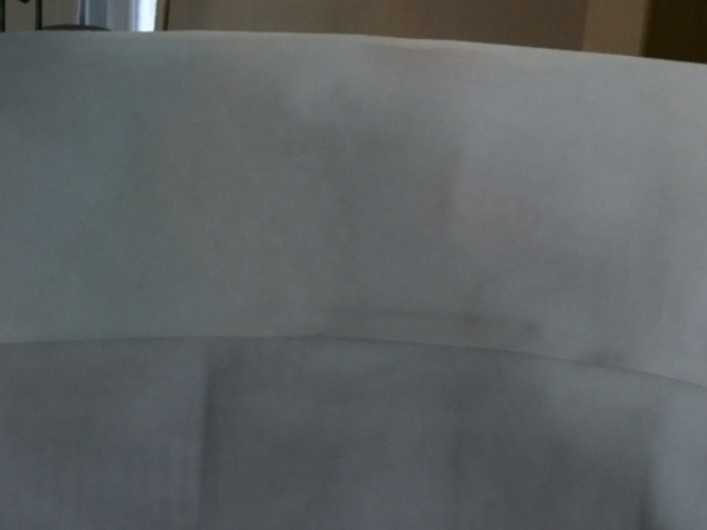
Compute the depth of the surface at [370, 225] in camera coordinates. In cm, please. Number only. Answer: 37.6
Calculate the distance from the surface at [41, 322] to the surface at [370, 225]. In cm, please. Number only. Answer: 4.6
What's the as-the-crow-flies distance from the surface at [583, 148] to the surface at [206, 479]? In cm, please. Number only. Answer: 6.6
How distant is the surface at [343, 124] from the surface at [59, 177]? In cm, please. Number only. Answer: 3.9
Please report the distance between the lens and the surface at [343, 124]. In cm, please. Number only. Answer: 37.5
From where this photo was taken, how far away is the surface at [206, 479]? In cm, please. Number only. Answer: 37.1
